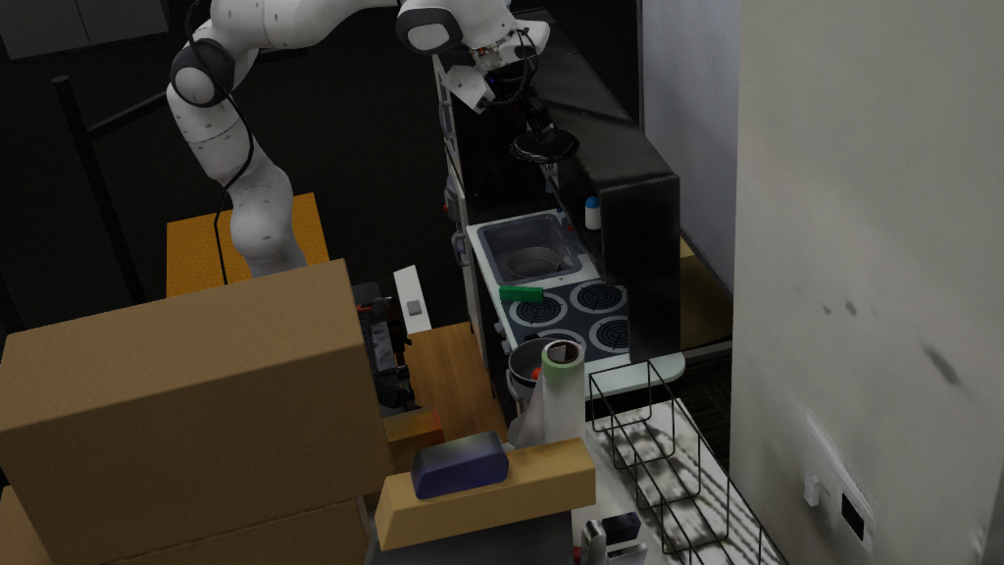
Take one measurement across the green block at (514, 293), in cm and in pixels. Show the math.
True span ≈ 9.3 cm
Edges: (499, 293), (544, 295)
Span in the image = sqrt((544 - 499)^2 + (295 - 293)^2) = 45 px
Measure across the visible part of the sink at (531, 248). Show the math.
True span ≈ 18.9 cm
Edges: (486, 258), (569, 240)
Span in the image = sqrt((569 - 486)^2 + (258 - 240)^2) = 85 px
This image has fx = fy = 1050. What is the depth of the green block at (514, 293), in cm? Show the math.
Depth = focal length * true span / span in the image = 1050 * 9.3 / 45 = 217.0 cm
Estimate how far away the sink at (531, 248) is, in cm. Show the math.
Depth = focal length * true span / span in the image = 1050 * 18.9 / 85 = 233.5 cm
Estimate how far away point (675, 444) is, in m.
1.440
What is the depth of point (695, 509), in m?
1.369
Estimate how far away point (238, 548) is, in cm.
114.8
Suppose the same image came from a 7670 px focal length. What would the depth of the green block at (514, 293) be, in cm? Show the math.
Depth = focal length * true span / span in the image = 7670 * 9.3 / 45 = 1585.1 cm
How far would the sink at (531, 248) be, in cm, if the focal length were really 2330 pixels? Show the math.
Depth = focal length * true span / span in the image = 2330 * 18.9 / 85 = 518.1 cm
